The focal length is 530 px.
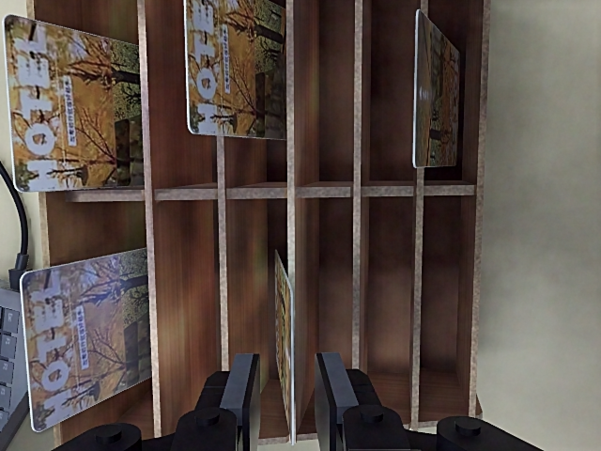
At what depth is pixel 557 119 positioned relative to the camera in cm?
27.9

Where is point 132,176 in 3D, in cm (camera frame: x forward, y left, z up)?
(20.5, 6.5, 1.9)

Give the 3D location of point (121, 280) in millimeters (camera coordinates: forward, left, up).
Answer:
(203, 69, -21)

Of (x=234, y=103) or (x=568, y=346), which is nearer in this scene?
(x=234, y=103)

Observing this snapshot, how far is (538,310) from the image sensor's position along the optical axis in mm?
292

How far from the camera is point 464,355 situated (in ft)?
0.789

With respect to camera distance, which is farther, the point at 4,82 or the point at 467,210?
the point at 4,82

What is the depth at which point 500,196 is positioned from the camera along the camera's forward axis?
288 mm

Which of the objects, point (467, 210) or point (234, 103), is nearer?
point (234, 103)

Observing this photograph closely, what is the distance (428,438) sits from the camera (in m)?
0.111

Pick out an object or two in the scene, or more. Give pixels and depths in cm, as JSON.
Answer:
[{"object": "card", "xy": [109, 347], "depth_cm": 19.9}]

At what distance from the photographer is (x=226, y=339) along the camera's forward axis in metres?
0.198

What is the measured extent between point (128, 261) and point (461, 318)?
0.508ft

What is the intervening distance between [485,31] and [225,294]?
141 millimetres

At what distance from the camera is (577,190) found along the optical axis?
11.06 inches

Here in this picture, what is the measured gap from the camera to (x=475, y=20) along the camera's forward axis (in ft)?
0.733

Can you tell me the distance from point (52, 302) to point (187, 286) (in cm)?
5.6

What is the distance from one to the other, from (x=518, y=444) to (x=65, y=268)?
0.488 feet
